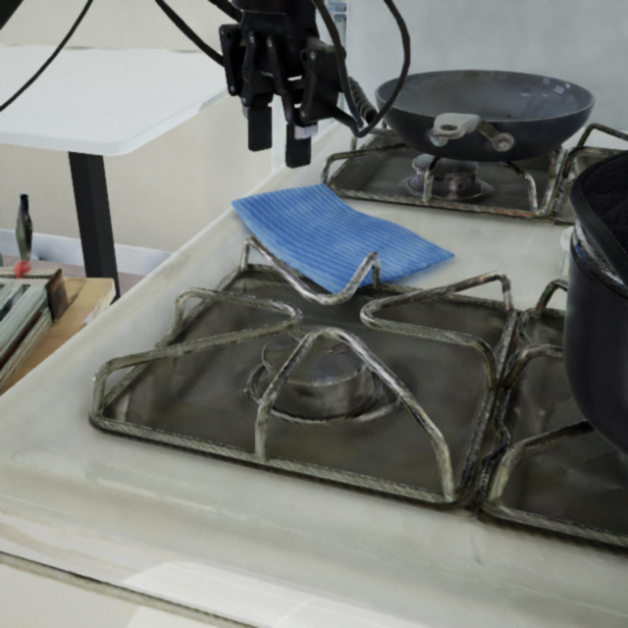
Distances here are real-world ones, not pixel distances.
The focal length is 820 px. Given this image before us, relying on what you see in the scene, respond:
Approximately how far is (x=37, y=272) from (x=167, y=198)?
1.777 meters

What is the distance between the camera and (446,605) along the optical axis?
0.332m

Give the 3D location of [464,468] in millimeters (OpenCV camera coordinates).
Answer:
(76, 78, 414)

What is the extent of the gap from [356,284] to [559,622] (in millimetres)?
261

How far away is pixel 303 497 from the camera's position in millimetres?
406

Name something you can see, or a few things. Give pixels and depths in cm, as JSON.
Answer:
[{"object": "blue fabric", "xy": [297, 230], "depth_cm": 68.4}, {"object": "burner grate", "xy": [427, 190], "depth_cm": 74.0}, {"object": "grey frying pan", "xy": [513, 108], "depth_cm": 86.2}]

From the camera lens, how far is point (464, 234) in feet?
2.295

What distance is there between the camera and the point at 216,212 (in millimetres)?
2499

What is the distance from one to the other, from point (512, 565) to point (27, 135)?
1.357 m

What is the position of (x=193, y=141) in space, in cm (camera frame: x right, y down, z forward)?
(-35.5, -50.9, 241.1)

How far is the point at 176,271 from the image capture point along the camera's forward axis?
1.990 ft

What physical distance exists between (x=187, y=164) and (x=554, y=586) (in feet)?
7.313

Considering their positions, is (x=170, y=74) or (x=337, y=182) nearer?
(x=337, y=182)

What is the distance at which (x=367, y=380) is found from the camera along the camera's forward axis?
51.4cm

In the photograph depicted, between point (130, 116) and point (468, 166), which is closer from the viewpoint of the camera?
point (468, 166)

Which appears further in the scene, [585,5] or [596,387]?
[585,5]

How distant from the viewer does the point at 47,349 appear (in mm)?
739

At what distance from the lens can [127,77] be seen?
189.9cm
